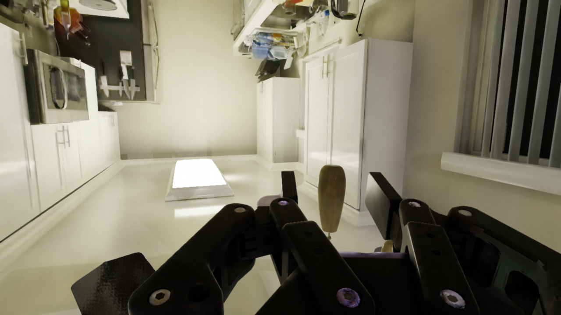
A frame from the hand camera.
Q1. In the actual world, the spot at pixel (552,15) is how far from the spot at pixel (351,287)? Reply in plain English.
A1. Straight line: 153 cm.

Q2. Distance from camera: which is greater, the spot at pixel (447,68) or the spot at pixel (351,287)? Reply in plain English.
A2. It would be the spot at pixel (447,68).

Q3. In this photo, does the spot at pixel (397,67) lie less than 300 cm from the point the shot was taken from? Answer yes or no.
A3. yes

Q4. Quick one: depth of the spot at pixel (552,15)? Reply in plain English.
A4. I'd estimate 108 cm.

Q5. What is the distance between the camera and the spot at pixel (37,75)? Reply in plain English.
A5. I'd estimate 152 cm.

